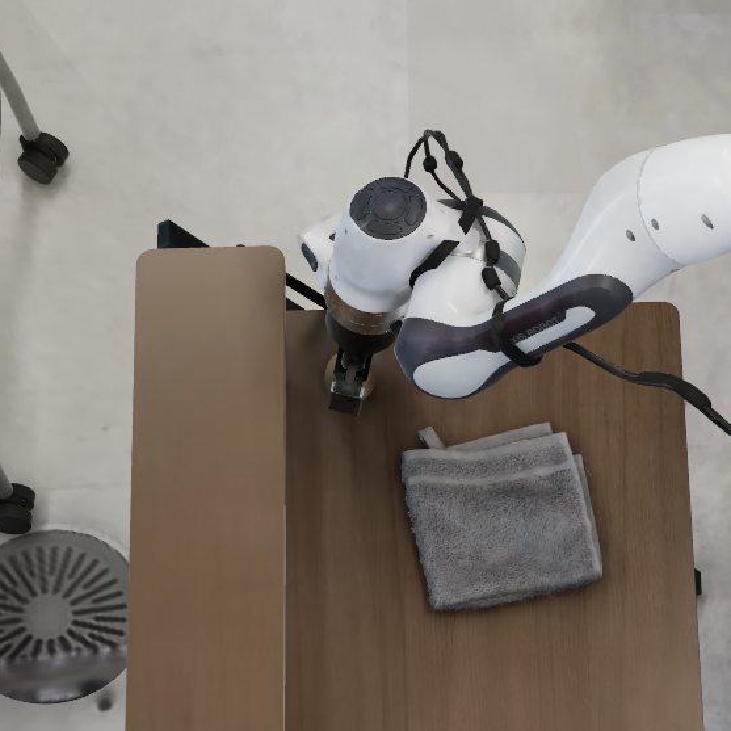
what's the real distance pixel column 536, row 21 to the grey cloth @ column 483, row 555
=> 1.35 meters
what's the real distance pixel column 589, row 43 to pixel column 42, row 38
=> 0.71 meters
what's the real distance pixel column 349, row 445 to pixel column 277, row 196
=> 1.04 meters
